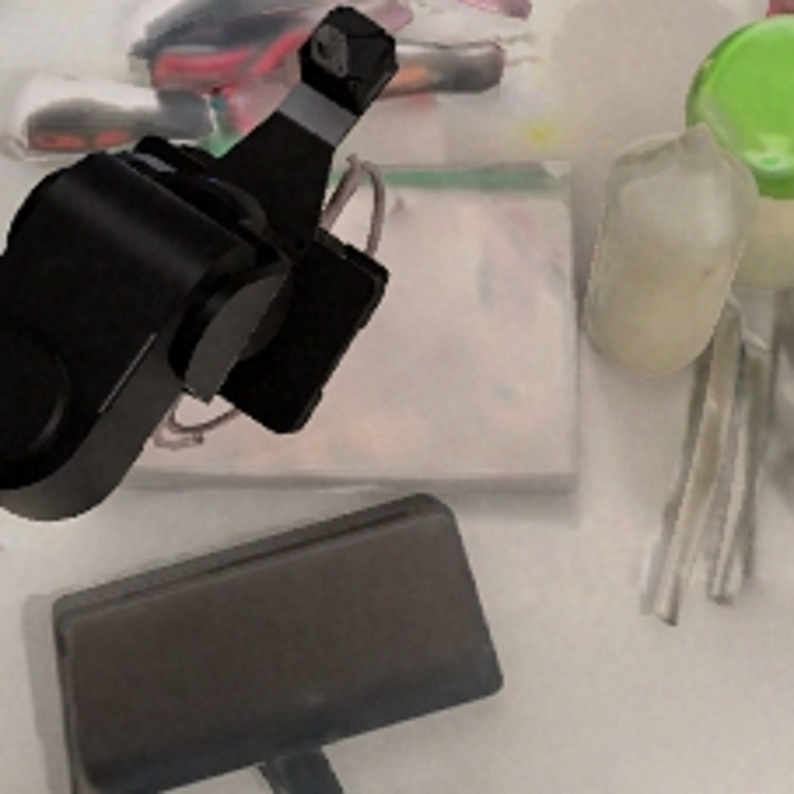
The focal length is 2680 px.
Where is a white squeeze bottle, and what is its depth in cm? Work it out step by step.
Pixel: (641, 281)
Edge pixels: (598, 236), (737, 261)
Apparent span = √((737 - 598)² + (261 - 236)²) = 141 px
True span ≈ 5.9 cm
Depth = focal length · true span / apparent span = 2680 · 5.9 / 141 = 112.1 cm
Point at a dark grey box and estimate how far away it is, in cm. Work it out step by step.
Pixel: (176, 697)
Edge pixels: (66, 768), (492, 646)
Apparent span = √((492 - 66)² + (768 - 646)²) = 443 px
True span ≈ 17.1 cm
Depth = focal length · true span / apparent span = 2680 · 17.1 / 443 = 103.4 cm
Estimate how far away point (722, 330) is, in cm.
112.3
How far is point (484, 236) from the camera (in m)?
1.132
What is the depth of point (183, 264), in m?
0.827
